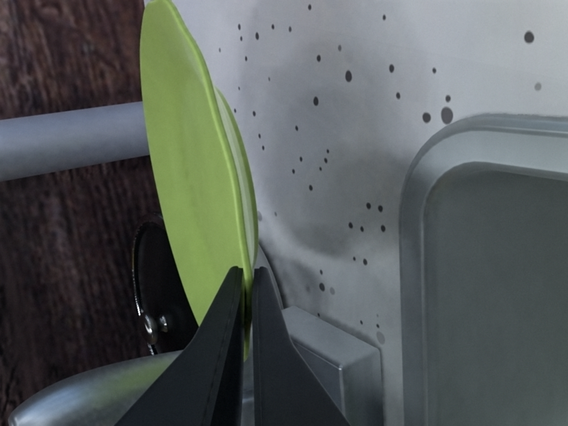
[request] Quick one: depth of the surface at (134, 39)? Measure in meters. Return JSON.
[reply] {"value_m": 0.314}
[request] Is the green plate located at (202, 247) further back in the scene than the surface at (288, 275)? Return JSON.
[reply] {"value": false}
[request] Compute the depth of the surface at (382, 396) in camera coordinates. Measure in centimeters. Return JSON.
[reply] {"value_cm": 21.6}
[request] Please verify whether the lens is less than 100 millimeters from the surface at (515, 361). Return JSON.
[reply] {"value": false}
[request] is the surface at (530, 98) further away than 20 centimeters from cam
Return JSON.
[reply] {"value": false}
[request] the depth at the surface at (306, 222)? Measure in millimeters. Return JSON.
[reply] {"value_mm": 233}
